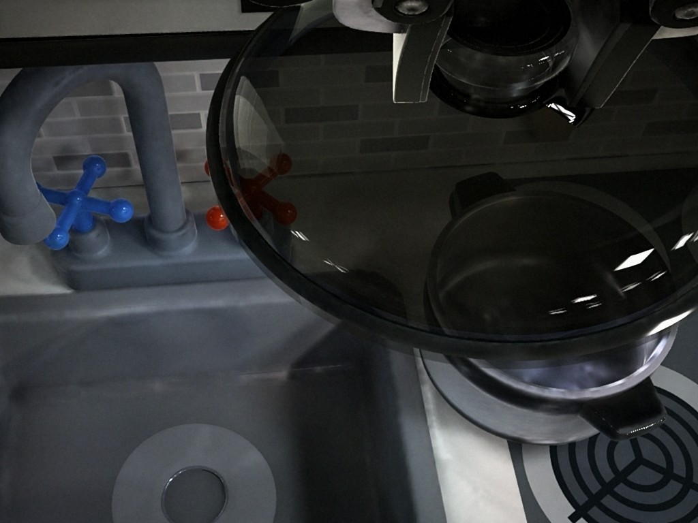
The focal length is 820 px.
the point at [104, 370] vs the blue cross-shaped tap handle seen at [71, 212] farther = point at [104, 370]
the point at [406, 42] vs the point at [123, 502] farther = point at [123, 502]
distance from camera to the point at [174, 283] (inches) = 18.1
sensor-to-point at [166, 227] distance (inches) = 17.1
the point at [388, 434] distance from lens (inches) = 17.0
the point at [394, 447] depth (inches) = 16.5
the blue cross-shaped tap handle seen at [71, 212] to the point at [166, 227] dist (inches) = 1.9
